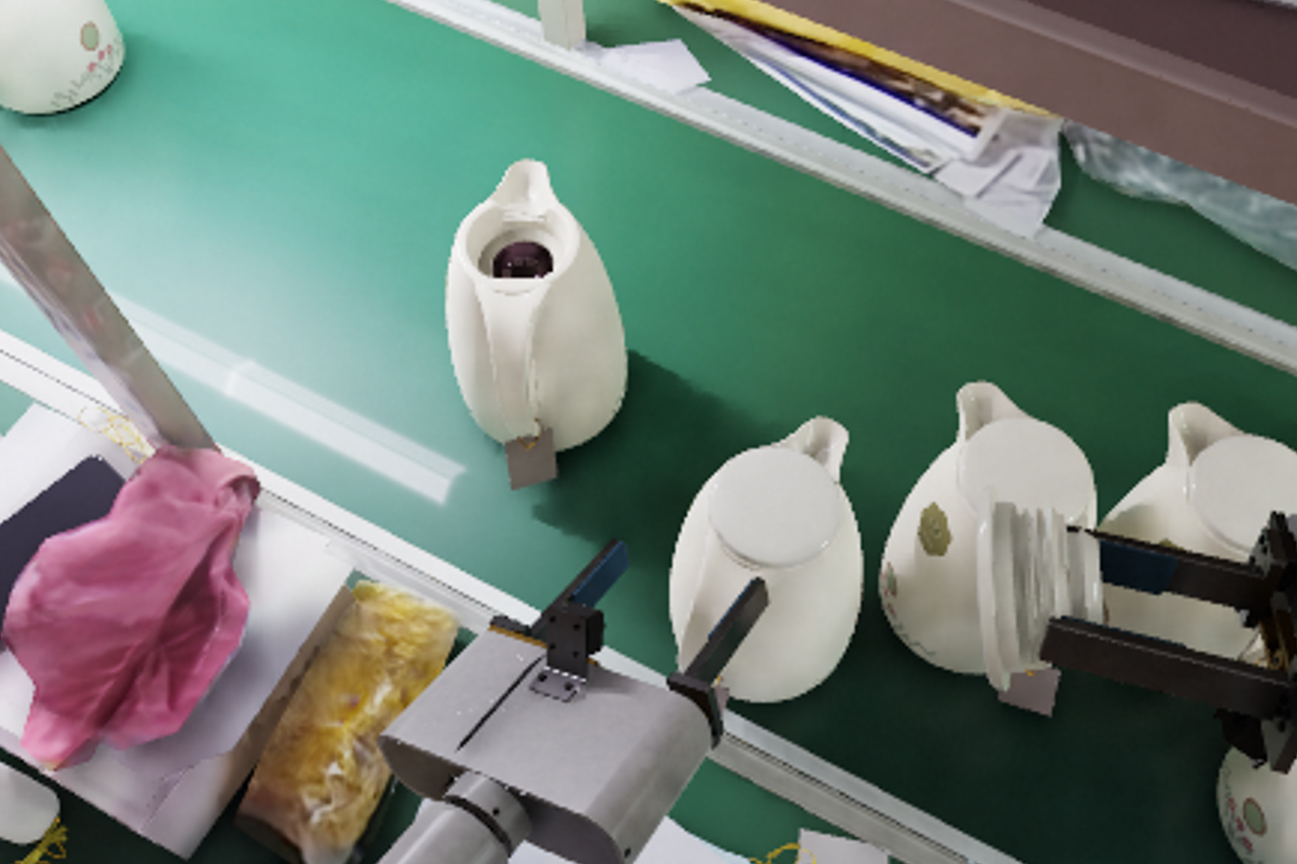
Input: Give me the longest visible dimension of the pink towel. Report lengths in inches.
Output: 9.4
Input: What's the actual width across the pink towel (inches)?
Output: 5.7
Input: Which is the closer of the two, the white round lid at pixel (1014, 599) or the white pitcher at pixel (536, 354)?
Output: white round lid
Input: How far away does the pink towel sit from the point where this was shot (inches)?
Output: 32.3
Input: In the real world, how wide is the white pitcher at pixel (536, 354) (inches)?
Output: 5.2
